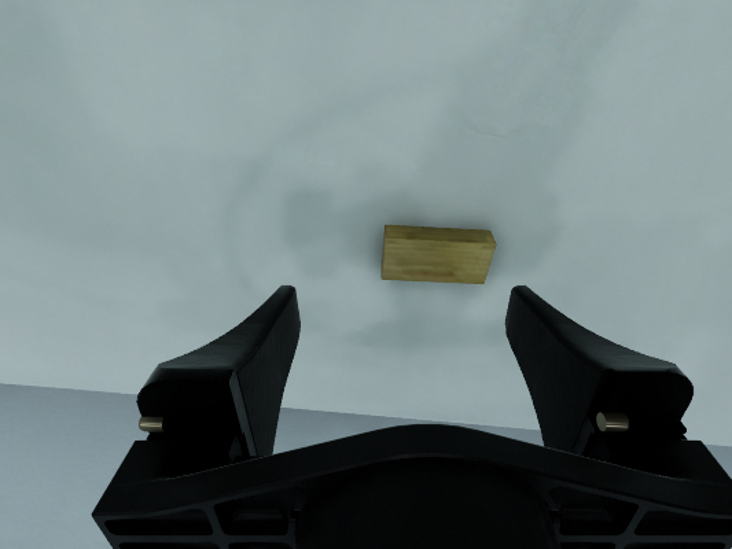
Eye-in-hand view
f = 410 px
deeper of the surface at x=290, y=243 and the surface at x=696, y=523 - The surface at x=290, y=243.
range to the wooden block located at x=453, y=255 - 22 centimetres.
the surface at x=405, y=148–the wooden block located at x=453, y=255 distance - 6 centimetres.
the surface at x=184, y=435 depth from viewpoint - 11 centimetres.
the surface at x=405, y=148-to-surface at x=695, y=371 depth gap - 11 centimetres.
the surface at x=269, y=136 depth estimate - 19 centimetres.
